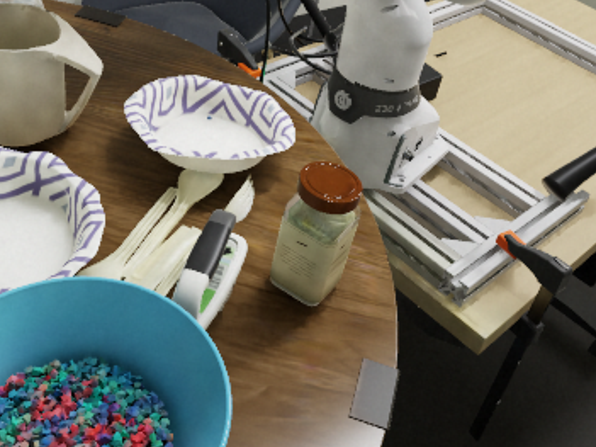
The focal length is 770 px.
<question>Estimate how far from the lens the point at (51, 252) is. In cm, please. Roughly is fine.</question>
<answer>58 cm</answer>
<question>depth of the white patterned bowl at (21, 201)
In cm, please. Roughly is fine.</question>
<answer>62 cm</answer>
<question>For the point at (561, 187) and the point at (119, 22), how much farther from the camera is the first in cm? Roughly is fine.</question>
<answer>23 cm</answer>
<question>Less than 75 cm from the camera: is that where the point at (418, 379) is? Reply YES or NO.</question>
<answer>NO</answer>
